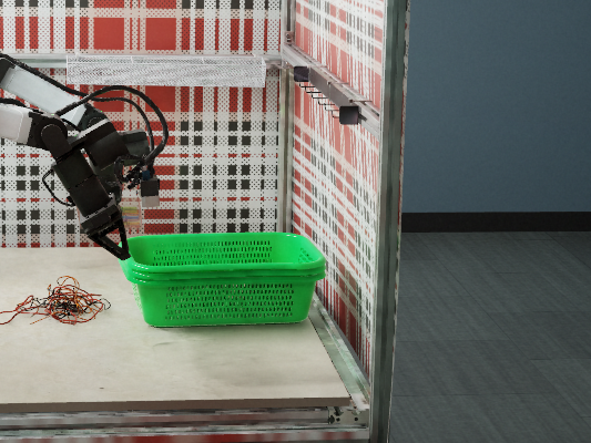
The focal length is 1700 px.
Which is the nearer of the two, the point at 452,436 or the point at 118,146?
the point at 118,146

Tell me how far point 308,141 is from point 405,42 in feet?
3.545

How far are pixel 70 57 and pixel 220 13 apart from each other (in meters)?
0.348

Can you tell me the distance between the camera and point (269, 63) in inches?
150.25

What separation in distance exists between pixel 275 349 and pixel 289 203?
88.2 cm

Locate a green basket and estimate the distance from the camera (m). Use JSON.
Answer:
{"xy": [152, 302], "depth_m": 3.136}

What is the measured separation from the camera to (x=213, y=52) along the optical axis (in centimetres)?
381.8

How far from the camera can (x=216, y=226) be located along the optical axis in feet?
12.807

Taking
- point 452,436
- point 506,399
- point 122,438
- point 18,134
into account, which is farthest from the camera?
point 506,399

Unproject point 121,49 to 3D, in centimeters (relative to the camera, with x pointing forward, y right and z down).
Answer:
(378.9, -38.8, -38.5)

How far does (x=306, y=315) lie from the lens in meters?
3.218

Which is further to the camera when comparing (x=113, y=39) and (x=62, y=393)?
(x=113, y=39)

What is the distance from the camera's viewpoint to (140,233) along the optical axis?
388.3 centimetres

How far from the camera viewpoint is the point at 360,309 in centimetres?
320.3

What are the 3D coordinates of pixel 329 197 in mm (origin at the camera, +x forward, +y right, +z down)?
(3485, 71, -49)

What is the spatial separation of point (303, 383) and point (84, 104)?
36.35 inches

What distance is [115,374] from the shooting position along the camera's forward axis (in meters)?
2.876

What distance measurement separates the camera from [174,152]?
3.854m
